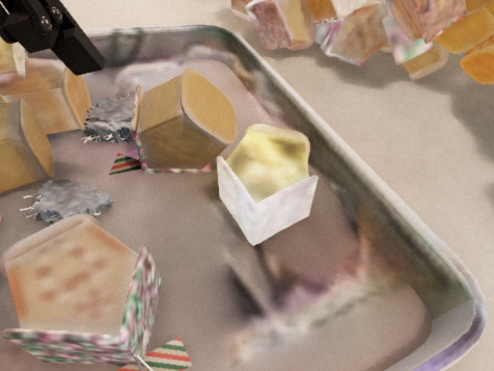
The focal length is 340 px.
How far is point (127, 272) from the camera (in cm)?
17.6
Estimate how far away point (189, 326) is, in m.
0.205
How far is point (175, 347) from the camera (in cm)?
19.0
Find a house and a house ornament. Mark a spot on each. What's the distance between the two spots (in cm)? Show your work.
House: pixel (272, 194), depth ≈ 22.4 cm
House ornament: pixel (101, 313), depth ≈ 16.3 cm
Offset across the image ≈ 10.0 cm
Depth offset = 22.4 - 16.3 = 6.1 cm
Distance = sqrt(offset across the image^2 + depth offset^2) = sqrt(10.0^2 + 6.1^2) = 11.7 cm
